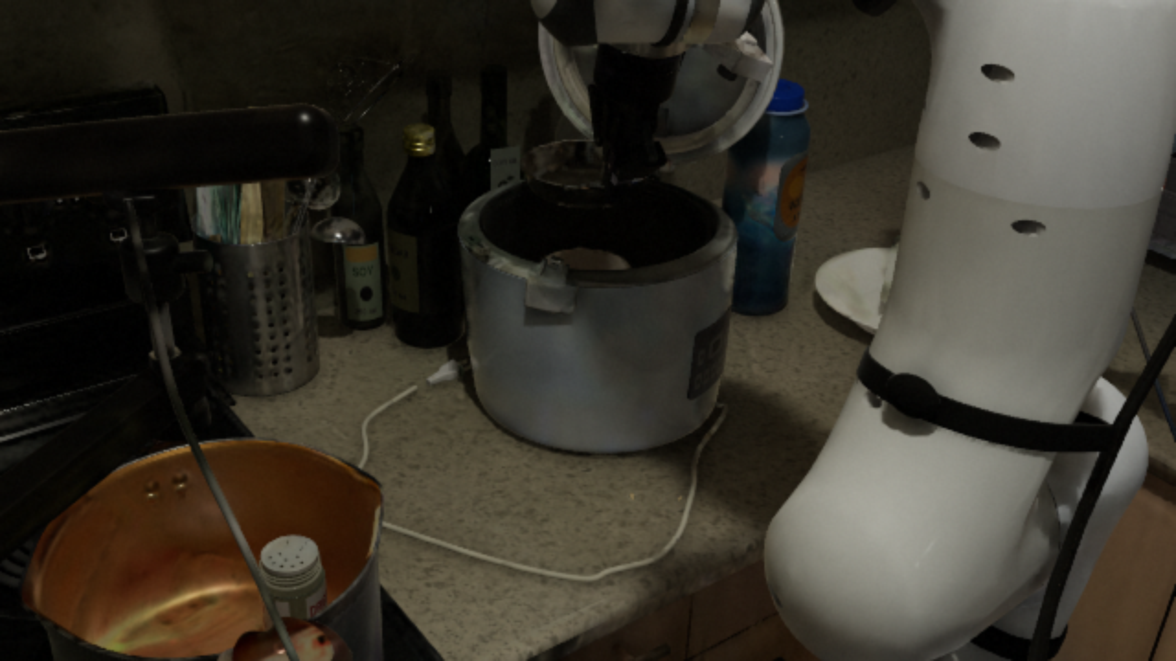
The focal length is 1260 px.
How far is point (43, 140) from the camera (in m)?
0.53
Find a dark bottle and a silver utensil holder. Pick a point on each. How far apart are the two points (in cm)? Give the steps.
Dark bottle: pixel (418, 305), depth ≈ 140.1 cm
Silver utensil holder: pixel (302, 355), depth ≈ 133.7 cm
Difference across the image ≈ 12.6 cm
Depth difference = 140.1 − 133.7 = 6.4 cm
Distance = √(difference across the image² + depth difference²) = √(12.6² + 6.4²) = 14.1 cm
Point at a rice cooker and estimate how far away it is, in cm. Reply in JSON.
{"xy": [642, 324], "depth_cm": 117.2}
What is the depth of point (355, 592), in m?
0.82
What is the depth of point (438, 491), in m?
1.21
